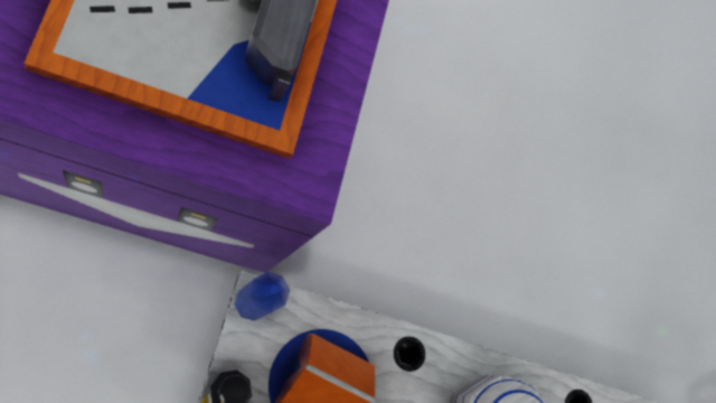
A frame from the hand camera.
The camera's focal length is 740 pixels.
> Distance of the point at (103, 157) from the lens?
~8.6in.
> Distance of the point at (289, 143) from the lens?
~8.9in.
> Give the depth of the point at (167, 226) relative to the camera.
~11.3in.
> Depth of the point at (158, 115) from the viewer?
~8.7in.
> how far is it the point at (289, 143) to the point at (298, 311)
~3.4in.
